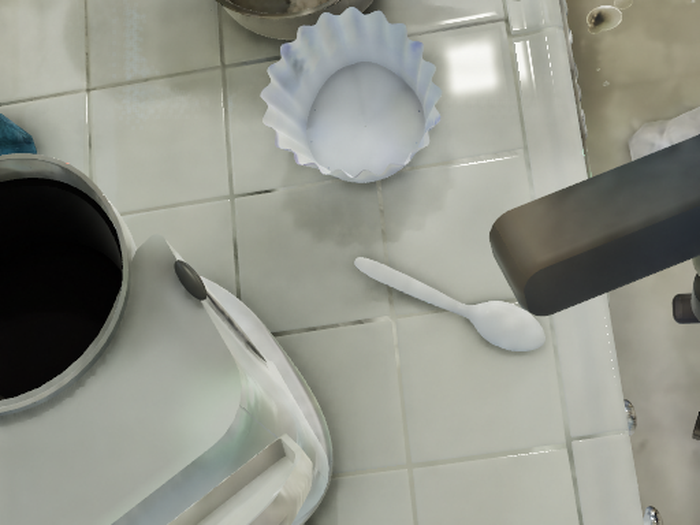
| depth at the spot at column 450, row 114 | 106 centimeters. |
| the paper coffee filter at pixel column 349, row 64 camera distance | 108 centimeters. |
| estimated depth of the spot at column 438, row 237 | 103 centimeters. |
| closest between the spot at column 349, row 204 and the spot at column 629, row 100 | The spot at column 349, row 204. |
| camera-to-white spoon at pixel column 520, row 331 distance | 99 centimeters. |
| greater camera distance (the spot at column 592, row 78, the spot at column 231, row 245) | The spot at column 592, row 78. |
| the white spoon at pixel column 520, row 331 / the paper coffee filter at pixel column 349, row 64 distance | 25 centimeters. |
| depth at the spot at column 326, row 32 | 104 centimeters. |
